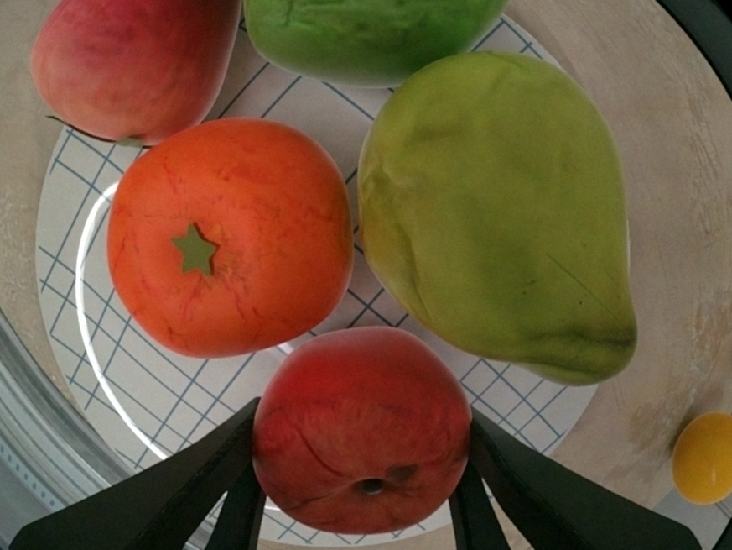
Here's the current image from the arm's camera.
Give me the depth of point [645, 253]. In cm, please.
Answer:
Looks like 12.1 centimetres.
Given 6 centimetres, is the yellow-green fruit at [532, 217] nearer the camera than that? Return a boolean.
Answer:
True
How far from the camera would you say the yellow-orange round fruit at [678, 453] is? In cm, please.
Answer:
Looks like 14.1 centimetres.
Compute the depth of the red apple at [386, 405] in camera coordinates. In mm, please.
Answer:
61 millimetres, roughly.
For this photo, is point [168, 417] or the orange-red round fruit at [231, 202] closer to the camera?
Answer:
The orange-red round fruit at [231, 202] is closer to the camera.
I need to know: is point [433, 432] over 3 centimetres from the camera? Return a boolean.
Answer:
True
